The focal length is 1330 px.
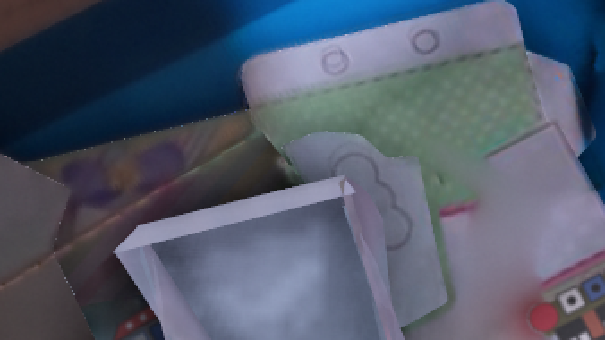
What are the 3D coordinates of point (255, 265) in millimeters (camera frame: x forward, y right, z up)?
(300, -11, -22)

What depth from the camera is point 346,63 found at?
302 millimetres

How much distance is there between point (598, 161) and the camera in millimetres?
312

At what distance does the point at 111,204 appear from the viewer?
0.993 ft

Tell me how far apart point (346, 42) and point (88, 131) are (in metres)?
0.063

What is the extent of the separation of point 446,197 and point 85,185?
83mm

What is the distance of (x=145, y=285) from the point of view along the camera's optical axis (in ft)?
0.851

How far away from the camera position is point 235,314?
0.987 feet

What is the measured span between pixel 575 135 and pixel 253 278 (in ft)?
0.263

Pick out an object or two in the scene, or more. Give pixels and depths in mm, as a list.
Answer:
- small open paper box (314, 262): 301 mm

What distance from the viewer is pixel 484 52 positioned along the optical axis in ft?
0.994

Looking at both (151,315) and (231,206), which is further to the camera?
(151,315)

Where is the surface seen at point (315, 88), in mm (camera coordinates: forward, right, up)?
(302, 3, 18)

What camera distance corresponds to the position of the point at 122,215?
30.3cm

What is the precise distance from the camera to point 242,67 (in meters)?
0.307
